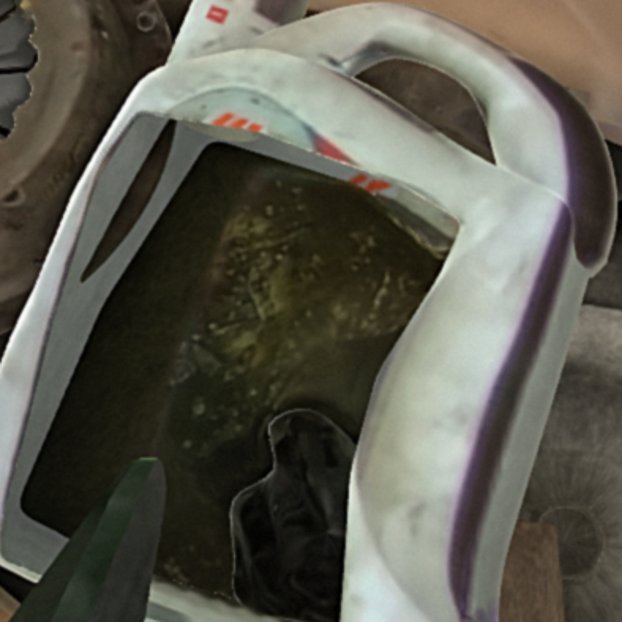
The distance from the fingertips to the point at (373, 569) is 8.0 inches.
